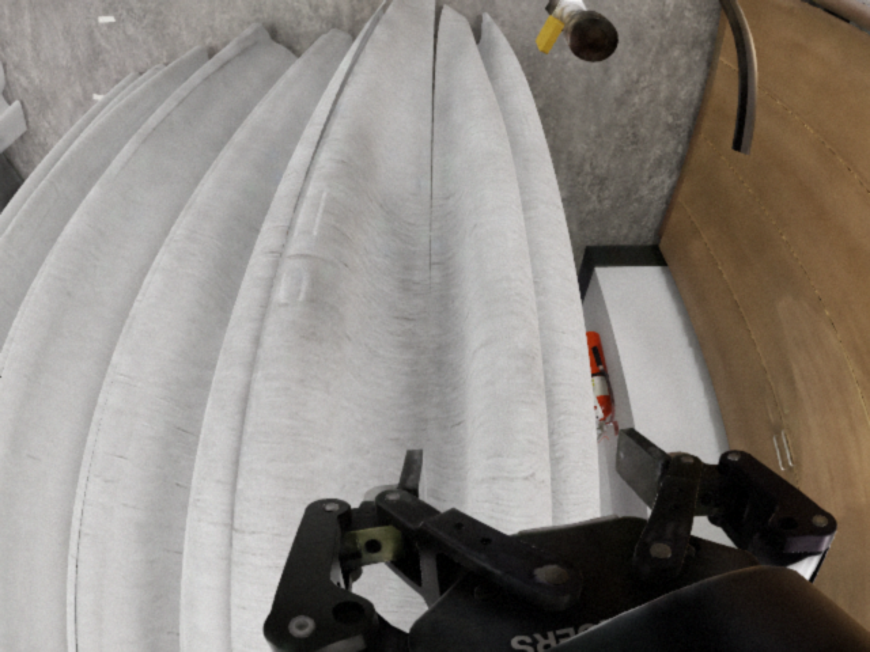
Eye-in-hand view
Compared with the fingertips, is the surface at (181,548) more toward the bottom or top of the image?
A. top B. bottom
B.
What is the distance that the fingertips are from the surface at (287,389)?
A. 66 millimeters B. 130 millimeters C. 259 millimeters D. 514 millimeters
B.
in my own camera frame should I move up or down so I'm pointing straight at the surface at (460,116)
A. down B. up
B.
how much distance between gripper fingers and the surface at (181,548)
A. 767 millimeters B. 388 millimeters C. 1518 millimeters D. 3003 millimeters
B.
